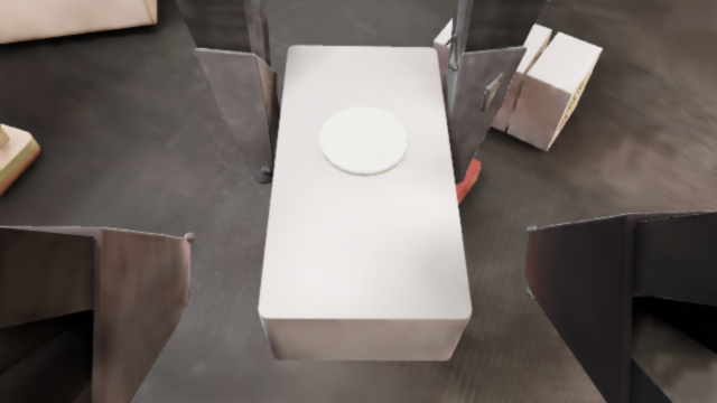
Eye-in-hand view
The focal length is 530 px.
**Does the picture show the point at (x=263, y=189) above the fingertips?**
Yes.

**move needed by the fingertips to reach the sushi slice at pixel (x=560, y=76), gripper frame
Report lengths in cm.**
8.6 to the right, 2.1 up, 14.3 forward

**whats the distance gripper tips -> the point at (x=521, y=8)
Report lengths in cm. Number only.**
5.7

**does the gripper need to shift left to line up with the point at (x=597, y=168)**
No.

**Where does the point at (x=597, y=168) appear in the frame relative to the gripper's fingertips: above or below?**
Above.

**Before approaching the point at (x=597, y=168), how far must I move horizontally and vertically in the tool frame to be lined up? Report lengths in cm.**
11.0 to the right, 2.1 down

